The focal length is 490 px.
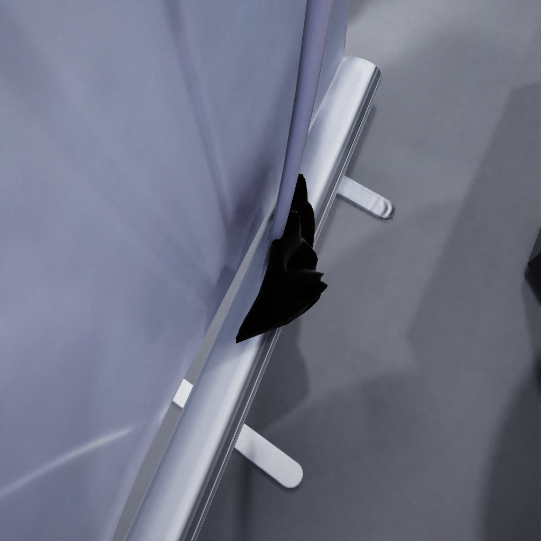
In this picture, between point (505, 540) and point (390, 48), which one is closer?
point (505, 540)

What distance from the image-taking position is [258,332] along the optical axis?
634 millimetres

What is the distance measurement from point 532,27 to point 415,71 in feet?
0.862

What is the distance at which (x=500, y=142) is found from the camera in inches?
35.28

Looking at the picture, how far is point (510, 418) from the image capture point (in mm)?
721

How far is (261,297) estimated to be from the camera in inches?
24.78

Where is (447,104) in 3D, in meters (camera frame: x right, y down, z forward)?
(0.334, -0.313, 0.933)

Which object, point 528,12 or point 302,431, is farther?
point 528,12

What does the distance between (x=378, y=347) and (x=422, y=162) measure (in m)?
0.352

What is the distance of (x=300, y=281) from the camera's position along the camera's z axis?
0.632 meters

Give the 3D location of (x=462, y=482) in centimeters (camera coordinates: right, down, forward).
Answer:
(26.9, 29.7, 69.3)

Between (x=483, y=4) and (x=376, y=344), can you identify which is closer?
(x=376, y=344)

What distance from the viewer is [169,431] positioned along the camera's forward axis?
0.738m

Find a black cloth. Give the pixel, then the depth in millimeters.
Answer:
[302, 289], 648 millimeters

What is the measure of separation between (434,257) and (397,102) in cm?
32.2

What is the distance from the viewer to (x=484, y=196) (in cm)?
85.7

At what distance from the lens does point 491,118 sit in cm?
91.7

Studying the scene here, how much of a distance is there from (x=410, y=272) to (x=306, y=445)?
1.055 feet
